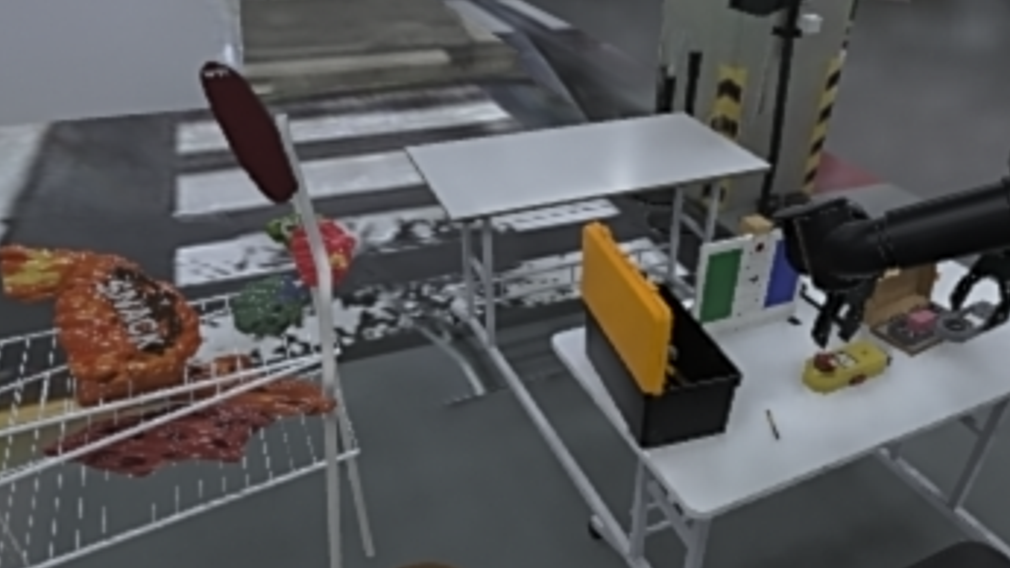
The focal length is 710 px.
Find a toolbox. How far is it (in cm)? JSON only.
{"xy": [627, 341], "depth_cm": 127.1}
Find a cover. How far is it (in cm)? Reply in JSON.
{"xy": [868, 349], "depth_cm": 154.9}
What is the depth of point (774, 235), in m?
1.554
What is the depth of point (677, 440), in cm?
134.4
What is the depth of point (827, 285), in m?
1.016
